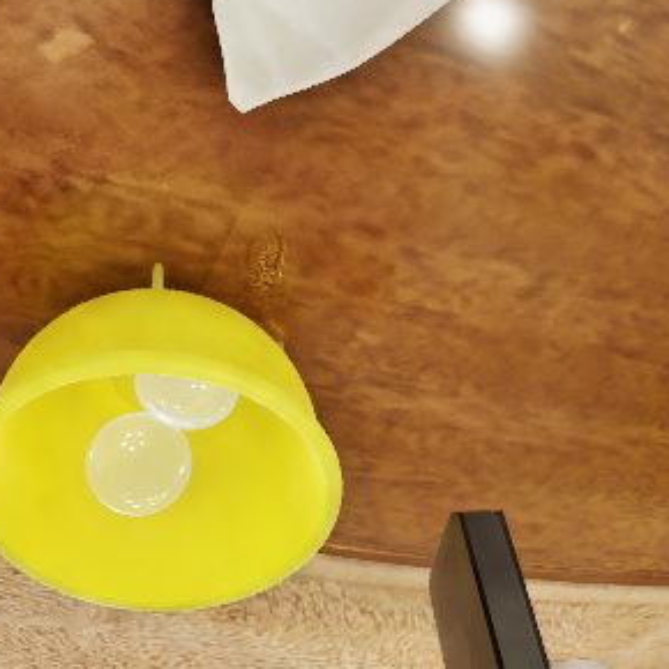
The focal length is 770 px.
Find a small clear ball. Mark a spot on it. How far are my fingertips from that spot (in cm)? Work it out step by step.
Where the fingertips would meet: at (188, 500), depth ~ 12.4 cm
Small clear ball: at (125, 453), depth ~ 14.0 cm
Forward = object depth - fingertip depth = 14.0 - 12.4 = 1.6 cm
Right of the fingertips ~ -1.3 cm
Down from the fingertips ~ -0.4 cm
Distance = sqrt(forward**2 + right**2 + down**2) = sqrt(1.6**2 + (-1.3)**2 + (-0.4)**2) = 2.1 cm
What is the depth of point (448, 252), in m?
0.132
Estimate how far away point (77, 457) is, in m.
0.145
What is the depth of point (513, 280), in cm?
13.6
